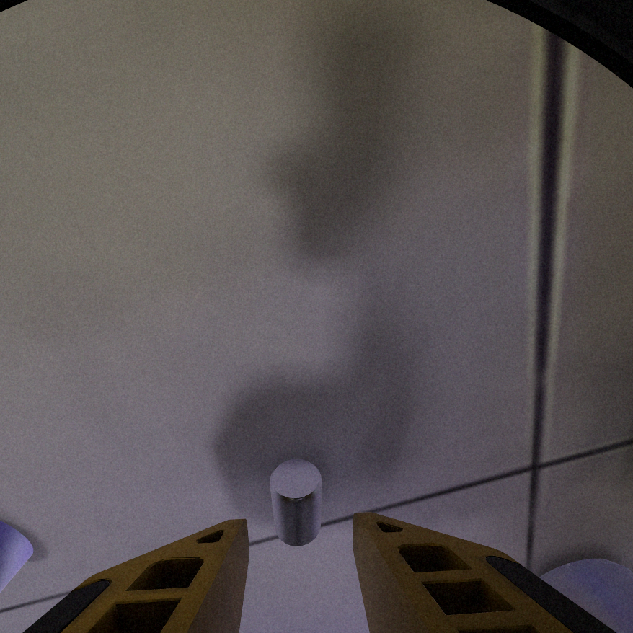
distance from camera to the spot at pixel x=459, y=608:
2 inches
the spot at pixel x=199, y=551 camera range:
2 inches
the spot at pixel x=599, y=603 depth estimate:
4 inches
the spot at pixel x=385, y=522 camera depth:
3 inches
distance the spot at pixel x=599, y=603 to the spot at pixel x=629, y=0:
8 inches
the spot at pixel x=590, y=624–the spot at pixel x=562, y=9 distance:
3 inches
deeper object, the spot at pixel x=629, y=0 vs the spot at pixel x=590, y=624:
The spot at pixel x=590, y=624
